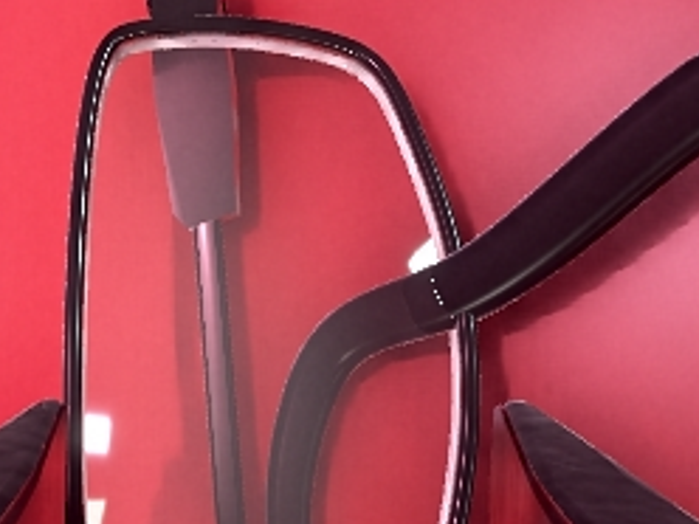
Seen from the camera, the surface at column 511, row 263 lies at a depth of 112 mm.
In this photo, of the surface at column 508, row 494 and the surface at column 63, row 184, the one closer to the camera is the surface at column 508, row 494.
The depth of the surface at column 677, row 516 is 91 mm.
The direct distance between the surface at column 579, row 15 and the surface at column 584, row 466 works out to 37 mm.
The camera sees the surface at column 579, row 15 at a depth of 119 mm.
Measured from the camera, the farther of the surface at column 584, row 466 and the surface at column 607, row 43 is the surface at column 607, row 43.
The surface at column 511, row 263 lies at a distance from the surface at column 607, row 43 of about 19 mm.
